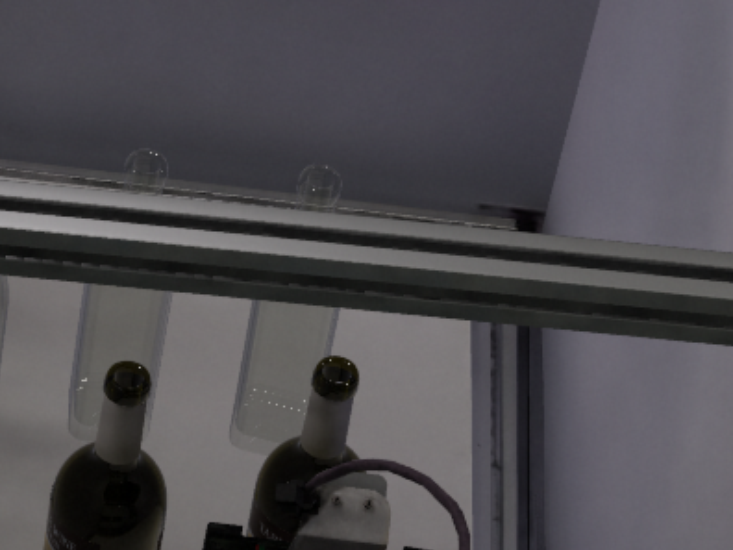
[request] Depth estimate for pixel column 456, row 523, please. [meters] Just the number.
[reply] 2.6
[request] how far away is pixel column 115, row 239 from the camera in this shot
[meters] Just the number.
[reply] 2.0
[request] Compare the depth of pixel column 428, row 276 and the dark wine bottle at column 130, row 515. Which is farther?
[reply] dark wine bottle at column 130, row 515
